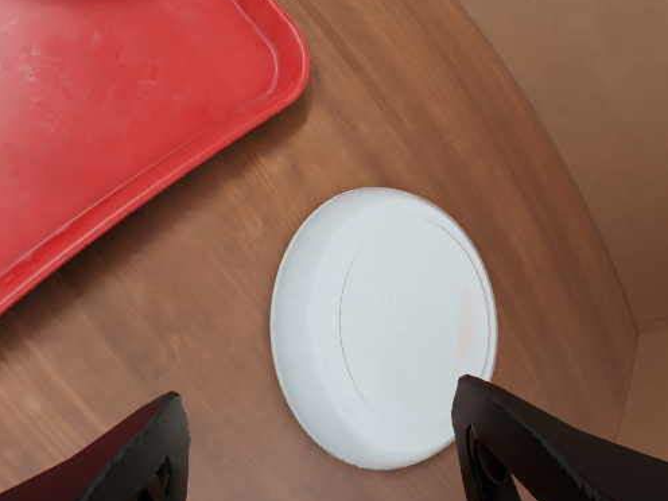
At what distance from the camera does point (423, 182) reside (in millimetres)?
316

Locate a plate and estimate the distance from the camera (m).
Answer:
(371, 323), 0.233 m

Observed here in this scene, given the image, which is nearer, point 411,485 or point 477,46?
point 411,485

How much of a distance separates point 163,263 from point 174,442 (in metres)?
0.131

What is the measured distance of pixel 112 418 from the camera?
0.547 feet

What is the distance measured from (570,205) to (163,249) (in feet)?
1.529

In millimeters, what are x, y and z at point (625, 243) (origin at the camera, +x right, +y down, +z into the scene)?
(395, -5, 493)

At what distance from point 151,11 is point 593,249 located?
21.44 inches

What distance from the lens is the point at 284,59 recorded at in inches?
10.02

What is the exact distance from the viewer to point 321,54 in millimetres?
285

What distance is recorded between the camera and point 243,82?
0.787ft

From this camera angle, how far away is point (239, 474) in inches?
7.66

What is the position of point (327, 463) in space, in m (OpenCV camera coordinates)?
(-0.002, 0.121, 0.224)

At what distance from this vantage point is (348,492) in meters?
0.227

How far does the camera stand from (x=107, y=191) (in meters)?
0.183

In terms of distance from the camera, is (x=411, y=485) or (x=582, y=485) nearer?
(x=582, y=485)

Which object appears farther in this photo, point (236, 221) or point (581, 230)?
point (581, 230)

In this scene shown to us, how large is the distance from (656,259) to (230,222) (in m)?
0.556
